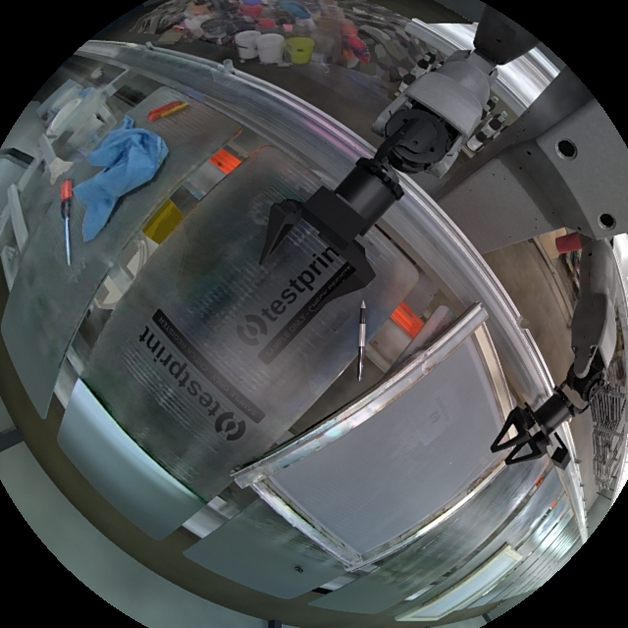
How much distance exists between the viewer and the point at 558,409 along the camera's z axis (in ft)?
0.788

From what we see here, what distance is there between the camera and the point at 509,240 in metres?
0.399

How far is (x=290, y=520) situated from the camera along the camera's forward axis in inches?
15.12

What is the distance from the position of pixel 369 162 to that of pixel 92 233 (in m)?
0.562

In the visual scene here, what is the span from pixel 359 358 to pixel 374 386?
0.194 feet

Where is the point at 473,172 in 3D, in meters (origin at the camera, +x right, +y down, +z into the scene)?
(0.304, -0.271, 0.342)

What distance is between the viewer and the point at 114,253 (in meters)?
0.373

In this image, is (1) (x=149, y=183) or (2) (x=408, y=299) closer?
(1) (x=149, y=183)

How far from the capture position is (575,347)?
0.255 meters

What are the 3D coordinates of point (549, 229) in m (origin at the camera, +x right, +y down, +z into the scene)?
(0.443, -0.159, 0.286)

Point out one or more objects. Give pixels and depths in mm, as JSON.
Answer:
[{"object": "marker pen", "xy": [361, 356], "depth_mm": 405}, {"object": "metal framed grey panel", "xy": [344, 485], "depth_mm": 410}, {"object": "blue cloth", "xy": [134, 147], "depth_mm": 349}]

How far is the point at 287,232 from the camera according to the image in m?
0.279

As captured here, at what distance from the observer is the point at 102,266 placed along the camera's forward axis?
36.9cm

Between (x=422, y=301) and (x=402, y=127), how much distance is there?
0.911m

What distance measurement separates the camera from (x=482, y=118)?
983 mm

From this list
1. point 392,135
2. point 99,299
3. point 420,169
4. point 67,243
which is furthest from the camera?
point 99,299

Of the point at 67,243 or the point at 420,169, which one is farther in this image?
the point at 67,243

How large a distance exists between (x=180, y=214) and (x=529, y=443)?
1556 mm
